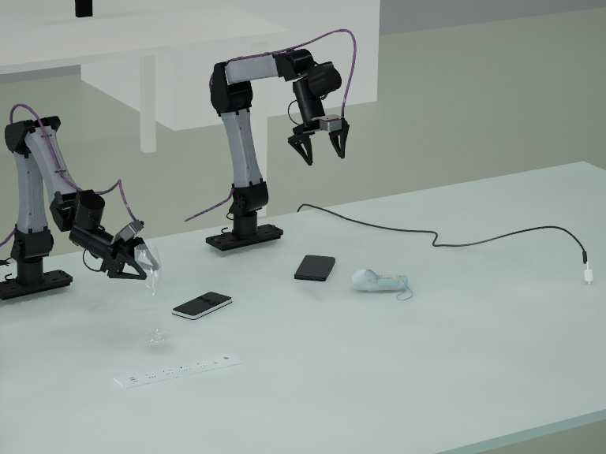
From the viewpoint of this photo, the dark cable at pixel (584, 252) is 464 centimetres away.
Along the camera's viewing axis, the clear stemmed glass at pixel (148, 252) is 412 centimetres out.
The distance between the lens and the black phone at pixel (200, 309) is 442 centimetres.
